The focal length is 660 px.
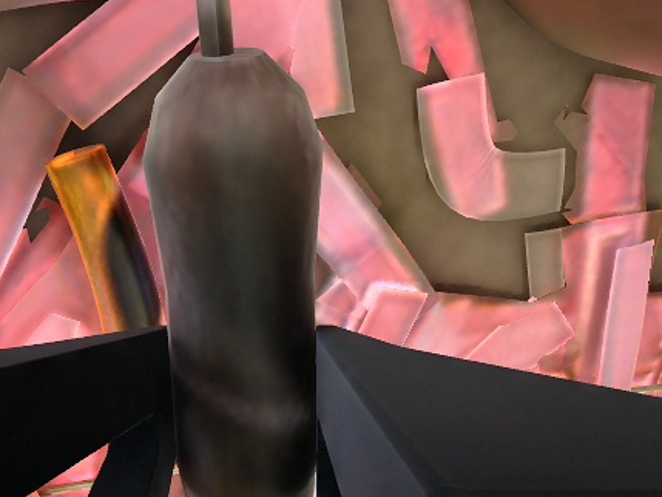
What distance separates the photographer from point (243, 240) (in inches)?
2.69

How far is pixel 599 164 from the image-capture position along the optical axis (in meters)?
0.176

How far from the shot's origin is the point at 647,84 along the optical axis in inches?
6.65

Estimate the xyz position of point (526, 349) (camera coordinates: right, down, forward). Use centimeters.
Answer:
(5.7, 2.9, 19.3)

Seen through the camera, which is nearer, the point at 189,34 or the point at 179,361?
the point at 179,361

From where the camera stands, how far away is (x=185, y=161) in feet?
0.216

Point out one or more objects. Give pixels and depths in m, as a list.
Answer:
- pink strip [613, 195]: 0.181 m
- dark handled screwdriver [256, 434]: 0.079 m

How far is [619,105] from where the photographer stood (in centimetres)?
17.0

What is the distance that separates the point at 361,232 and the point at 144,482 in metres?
0.093

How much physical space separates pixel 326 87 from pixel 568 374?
0.116 metres

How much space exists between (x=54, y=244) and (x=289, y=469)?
94 millimetres

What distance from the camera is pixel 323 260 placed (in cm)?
16.7

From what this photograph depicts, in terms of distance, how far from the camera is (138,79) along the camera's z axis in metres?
0.134

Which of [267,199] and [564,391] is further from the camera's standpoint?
[267,199]

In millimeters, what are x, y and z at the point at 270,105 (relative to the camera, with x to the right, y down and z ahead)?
(-6, -14, 65)

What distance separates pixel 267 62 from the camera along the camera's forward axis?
0.068 meters

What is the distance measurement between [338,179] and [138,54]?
0.050 meters

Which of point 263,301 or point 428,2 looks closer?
point 263,301
